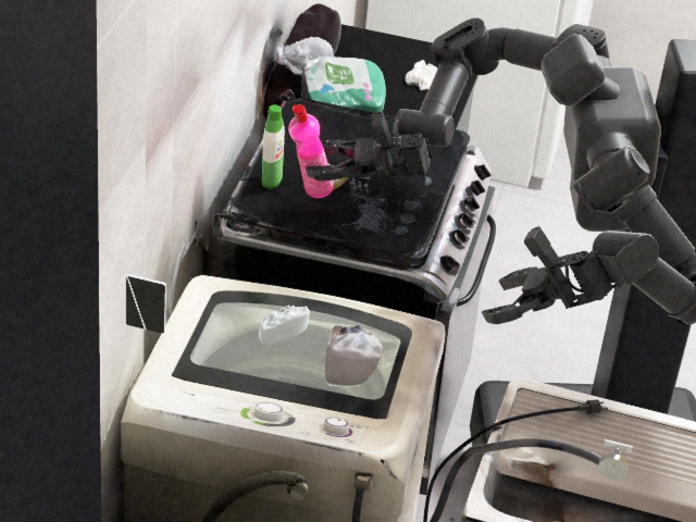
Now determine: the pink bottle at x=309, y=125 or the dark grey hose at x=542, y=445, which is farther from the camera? It's the pink bottle.
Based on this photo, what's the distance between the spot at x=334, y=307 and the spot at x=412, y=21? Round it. ~1.8 m
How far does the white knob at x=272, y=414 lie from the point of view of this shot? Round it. About 3.5 m from the camera.
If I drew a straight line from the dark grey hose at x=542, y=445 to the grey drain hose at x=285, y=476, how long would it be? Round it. Around 0.5 m.
